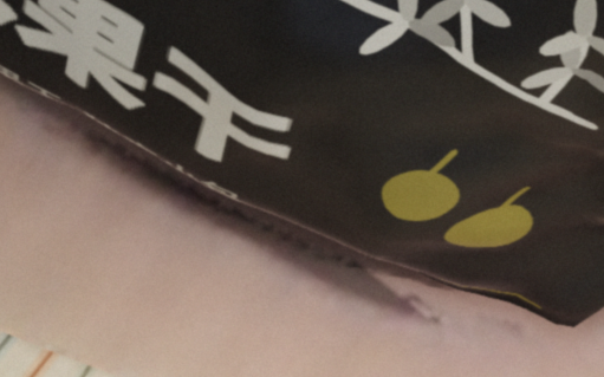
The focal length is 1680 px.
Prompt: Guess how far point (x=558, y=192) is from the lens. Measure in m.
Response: The camera is 0.332m from point (x=558, y=192).

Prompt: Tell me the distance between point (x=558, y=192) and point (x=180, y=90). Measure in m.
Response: About 0.078m.

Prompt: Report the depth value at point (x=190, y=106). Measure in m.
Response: 0.340m from the camera.

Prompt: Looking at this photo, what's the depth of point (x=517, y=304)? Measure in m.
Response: Somewhere near 0.366m.

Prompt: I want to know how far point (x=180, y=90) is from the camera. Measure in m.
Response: It's roughly 0.338m from the lens.

